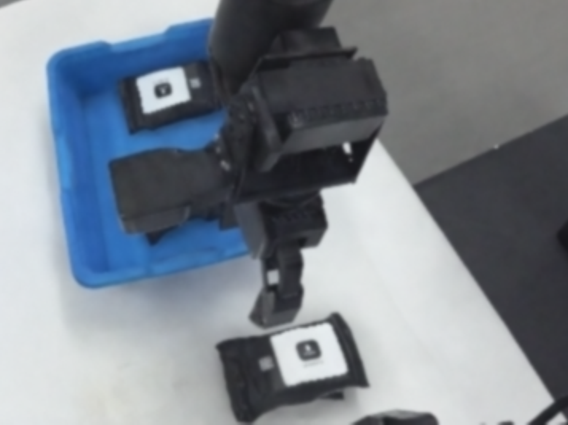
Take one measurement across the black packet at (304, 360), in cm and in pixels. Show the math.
Physical span ≈ 12.8 cm
Edge pixels: (237, 381), (356, 345)
Apparent span = √((356 - 237)² + (381 - 345)²) = 124 px
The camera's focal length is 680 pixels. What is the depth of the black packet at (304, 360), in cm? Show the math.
Depth = focal length × physical span / apparent span = 680 × 12.8 / 124 = 70.2 cm
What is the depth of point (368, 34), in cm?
189.7
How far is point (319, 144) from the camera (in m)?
0.447
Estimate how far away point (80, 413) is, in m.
0.710
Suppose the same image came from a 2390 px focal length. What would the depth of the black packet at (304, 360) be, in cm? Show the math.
Depth = focal length × physical span / apparent span = 2390 × 12.8 / 124 = 246.7 cm
